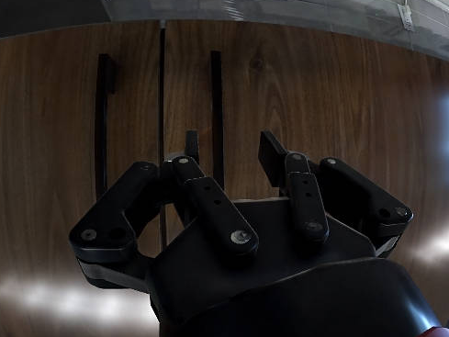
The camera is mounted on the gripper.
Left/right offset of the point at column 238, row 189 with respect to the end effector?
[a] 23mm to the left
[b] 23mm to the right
[b] 23mm to the right
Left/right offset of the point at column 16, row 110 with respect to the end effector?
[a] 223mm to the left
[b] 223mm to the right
[a] 223mm to the left
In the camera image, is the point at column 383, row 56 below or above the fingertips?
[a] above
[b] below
[a] above
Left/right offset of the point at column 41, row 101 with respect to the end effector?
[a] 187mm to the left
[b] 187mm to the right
[a] 187mm to the left
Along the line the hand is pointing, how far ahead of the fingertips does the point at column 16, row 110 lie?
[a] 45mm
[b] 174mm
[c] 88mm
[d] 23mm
[c] 88mm
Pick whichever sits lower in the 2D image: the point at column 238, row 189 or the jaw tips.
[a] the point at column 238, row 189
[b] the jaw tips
[a] the point at column 238, row 189
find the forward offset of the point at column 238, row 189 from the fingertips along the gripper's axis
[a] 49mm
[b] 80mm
[a] 49mm
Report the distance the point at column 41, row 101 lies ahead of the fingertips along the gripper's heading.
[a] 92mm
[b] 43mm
[a] 92mm
